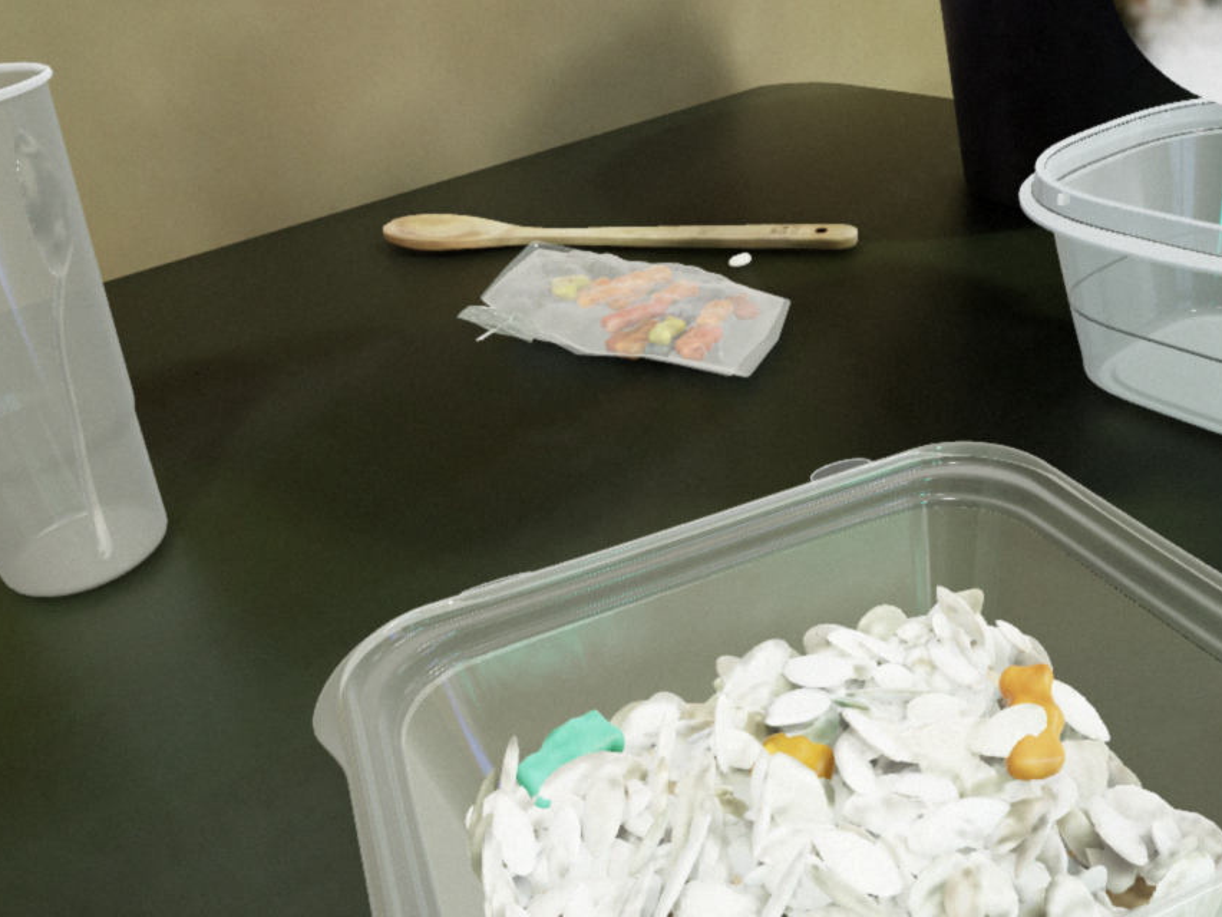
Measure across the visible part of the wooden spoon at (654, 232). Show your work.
Physical size ≈ 29.9 cm
Endpoints: (383, 232), (857, 232)
Size in the image = 857 - 383 = 474 px
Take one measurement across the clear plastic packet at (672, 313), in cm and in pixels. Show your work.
Physical size ≈ 15.2 cm
Endpoints: (487, 287), (781, 329)
Size in the image = √((781 - 487)² + (329 - 287)²) = 297 px
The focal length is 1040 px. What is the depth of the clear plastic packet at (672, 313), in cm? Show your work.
Depth = focal length × physical size / size in the image = 1040 × 15.2 / 297 = 53.2 cm
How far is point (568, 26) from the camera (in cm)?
82.0
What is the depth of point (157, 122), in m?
0.68
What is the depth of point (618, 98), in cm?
87.0
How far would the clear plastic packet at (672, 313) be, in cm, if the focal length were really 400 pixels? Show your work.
Depth = focal length × physical size / size in the image = 400 × 15.2 / 297 = 20.5 cm
